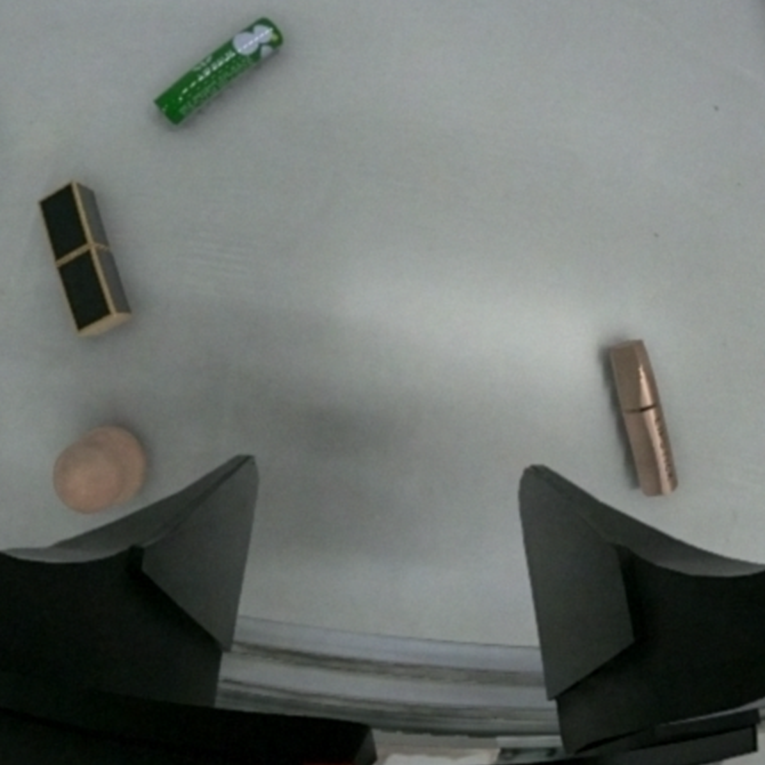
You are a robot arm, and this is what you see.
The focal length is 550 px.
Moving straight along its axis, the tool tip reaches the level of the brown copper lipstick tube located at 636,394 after 8.5 centimeters.
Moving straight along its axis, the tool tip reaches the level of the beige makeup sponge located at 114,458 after 4.4 centimeters.
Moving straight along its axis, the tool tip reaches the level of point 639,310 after 12.9 centimeters.
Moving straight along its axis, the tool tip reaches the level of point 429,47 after 21.4 centimeters.
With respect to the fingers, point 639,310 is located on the right.
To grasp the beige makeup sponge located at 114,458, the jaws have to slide left.
